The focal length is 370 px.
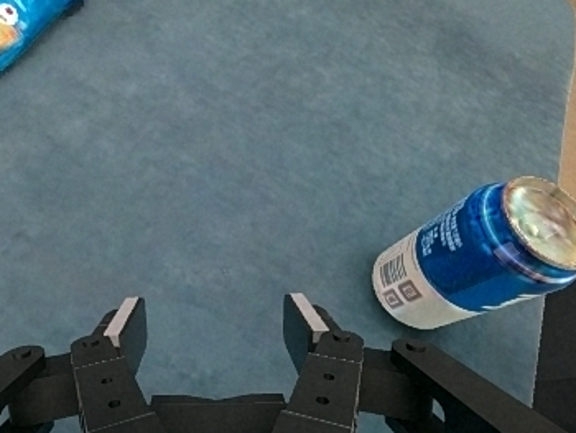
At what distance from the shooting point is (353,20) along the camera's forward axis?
0.49 metres

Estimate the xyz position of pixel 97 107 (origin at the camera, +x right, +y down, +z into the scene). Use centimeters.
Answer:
(-16.2, -9.1, 29.4)

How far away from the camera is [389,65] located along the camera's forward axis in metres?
0.47

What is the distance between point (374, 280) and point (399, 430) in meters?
0.19

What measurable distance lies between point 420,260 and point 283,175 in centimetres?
12.9

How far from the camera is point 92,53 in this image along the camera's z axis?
32.1cm

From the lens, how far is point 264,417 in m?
0.08

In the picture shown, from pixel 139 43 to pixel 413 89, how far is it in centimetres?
29.2

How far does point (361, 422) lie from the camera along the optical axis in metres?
0.25

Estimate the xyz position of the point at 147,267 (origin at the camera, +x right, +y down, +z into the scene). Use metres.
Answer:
(-0.101, 0.037, 0.244)

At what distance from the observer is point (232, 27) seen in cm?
40.7

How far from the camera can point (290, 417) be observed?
6.5cm

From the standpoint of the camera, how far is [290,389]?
242 mm

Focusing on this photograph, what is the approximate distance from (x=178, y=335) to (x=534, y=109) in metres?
0.48

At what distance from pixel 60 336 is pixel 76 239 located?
68 millimetres

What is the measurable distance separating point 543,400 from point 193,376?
0.42 meters

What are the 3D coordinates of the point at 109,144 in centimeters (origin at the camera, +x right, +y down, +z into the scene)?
(-14.6, -5.8, 28.1)

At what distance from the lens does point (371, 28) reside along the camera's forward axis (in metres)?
0.49
